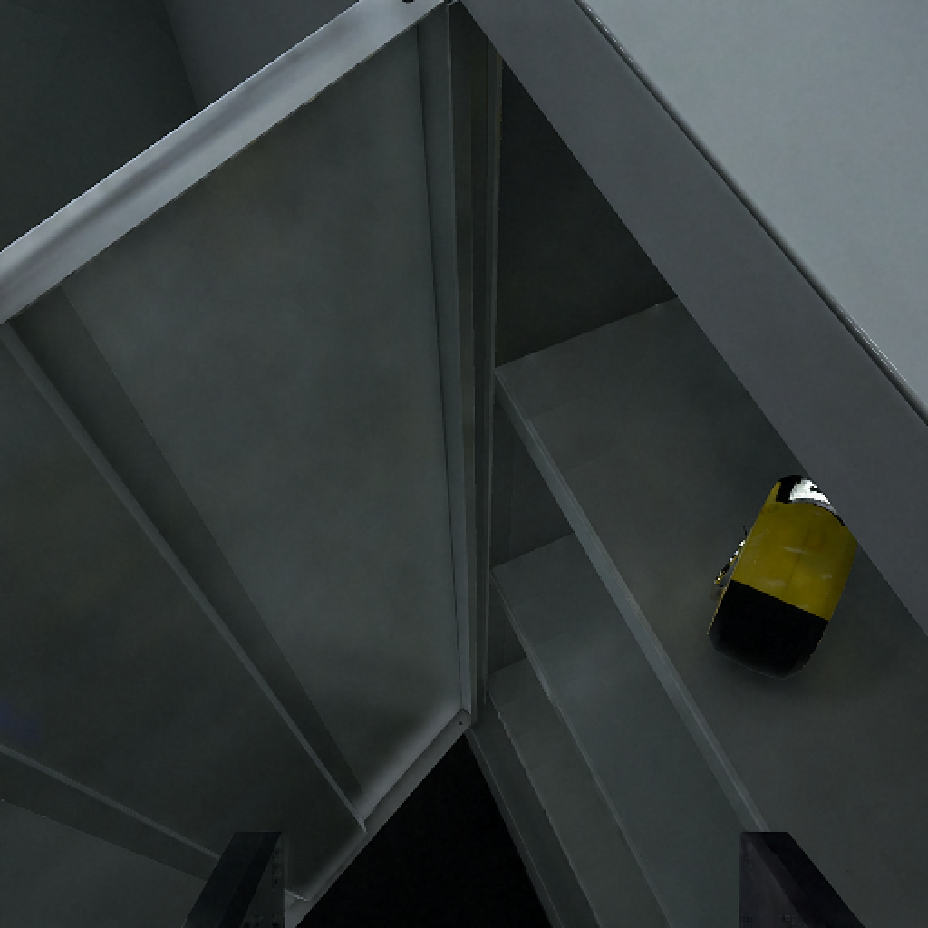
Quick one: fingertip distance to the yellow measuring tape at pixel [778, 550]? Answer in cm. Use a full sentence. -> The straight-line distance between the gripper tips and the yellow measuring tape at pixel [778, 550] is 28.7 centimeters.
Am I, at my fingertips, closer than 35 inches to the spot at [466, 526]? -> yep
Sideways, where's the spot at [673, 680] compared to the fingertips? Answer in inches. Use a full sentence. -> The arm's lateral step to align the jaws with the spot at [673, 680] is 3.8 inches right.
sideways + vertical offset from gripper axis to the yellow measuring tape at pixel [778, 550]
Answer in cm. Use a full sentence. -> To line the gripper up with the yellow measuring tape at pixel [778, 550] in its own frame, it should move 13.0 centimeters right and 1.9 centimeters up.
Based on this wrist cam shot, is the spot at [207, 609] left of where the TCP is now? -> yep
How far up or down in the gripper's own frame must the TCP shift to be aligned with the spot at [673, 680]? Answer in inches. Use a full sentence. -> For the arm to point straight at the spot at [673, 680], its up/down shift in the end effector's frame is 2.1 inches down.
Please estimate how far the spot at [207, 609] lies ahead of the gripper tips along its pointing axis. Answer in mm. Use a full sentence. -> Counting only the direction the gripper points, the spot at [207, 609] is ahead of the jaw tips by 267 millimeters.
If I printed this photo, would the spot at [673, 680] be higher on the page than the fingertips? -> Yep.
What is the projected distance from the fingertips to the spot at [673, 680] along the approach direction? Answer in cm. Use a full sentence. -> Depth-wise, along the approach, the spot at [673, 680] lies in front of the fingers by 31.0 centimeters.
